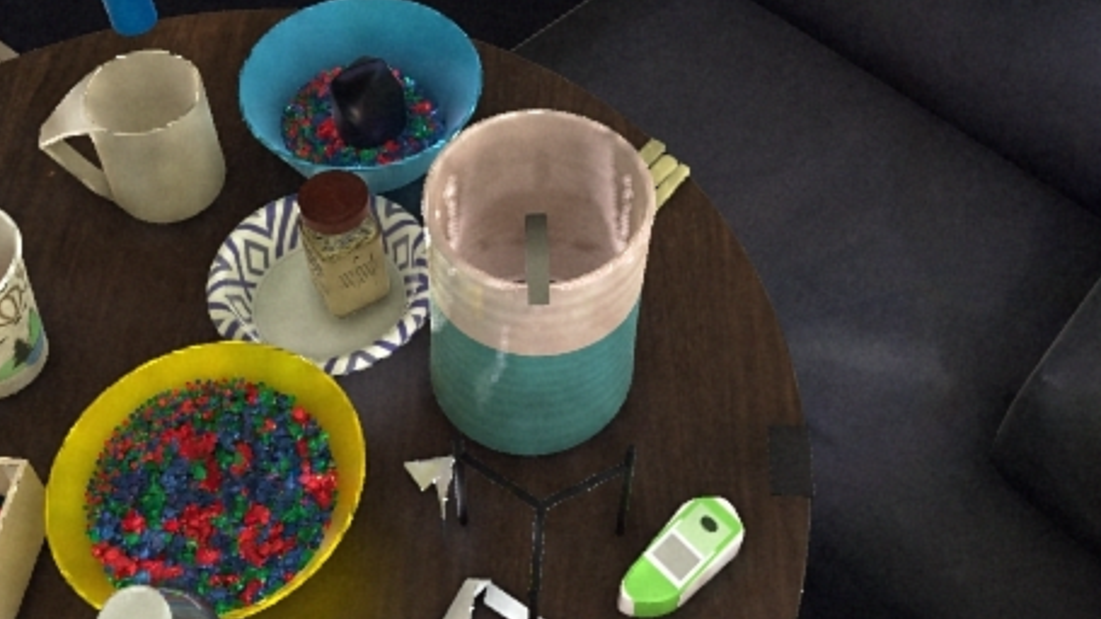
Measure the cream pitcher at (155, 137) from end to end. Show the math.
Actual size ≈ 12.0 cm
Edges: (84, 79), (219, 190)
Size in the image = √((219 − 84)² + (190 − 79)²) = 175 px
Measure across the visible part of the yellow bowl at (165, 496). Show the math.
Actual size ≈ 17.5 cm
Edges: (53, 461), (360, 496)
Size in the image = √((360 − 53)² + (496 − 461)²) = 309 px
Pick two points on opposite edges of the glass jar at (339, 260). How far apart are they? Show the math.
Actual size ≈ 5.5 cm
Edges: (307, 267), (384, 252)
Size in the image = √((384 − 307)² + (267 − 252)²) = 78 px
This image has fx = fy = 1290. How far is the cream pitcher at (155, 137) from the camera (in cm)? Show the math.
Distance = focal length × actual size / size in the image = 1290 × 12.0 / 175 = 88.5 cm
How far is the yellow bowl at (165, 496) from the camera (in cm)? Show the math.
Distance = focal length × actual size / size in the image = 1290 × 17.5 / 309 = 73.1 cm
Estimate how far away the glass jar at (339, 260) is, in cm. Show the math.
Distance = focal length × actual size / size in the image = 1290 × 5.5 / 78 = 91.0 cm
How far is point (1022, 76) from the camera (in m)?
1.80
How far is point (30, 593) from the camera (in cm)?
75.2
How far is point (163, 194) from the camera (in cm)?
89.7
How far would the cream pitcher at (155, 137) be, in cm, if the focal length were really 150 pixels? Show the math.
Distance = focal length × actual size / size in the image = 150 × 12.0 / 175 = 10.3 cm
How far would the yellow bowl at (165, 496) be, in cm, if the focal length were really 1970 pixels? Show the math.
Distance = focal length × actual size / size in the image = 1970 × 17.5 / 309 = 111.6 cm
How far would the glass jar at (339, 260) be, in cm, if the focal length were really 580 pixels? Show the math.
Distance = focal length × actual size / size in the image = 580 × 5.5 / 78 = 40.9 cm
